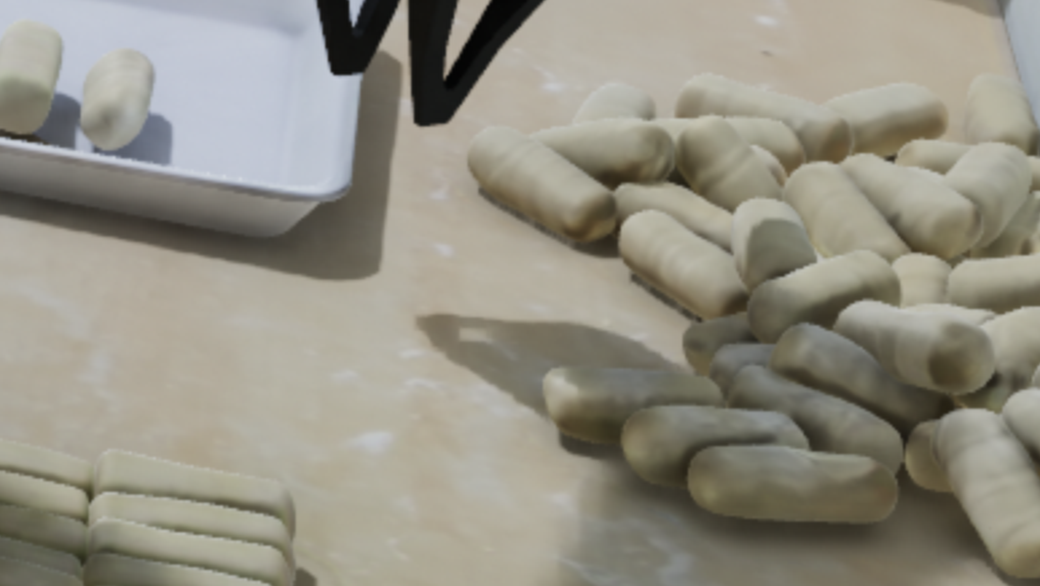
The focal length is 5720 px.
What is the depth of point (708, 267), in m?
2.048
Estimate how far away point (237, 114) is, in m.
2.143
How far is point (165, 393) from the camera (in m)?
1.913
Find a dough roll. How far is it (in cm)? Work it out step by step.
Position in the image: (740, 474)
Edges: (688, 483), (897, 483)
Size in the image = 897 - 688 = 209 px
True size ≈ 7.2 cm
Distance from the camera = focal length × true size / size in the image = 5720 × 7.2 / 209 = 197.1 cm
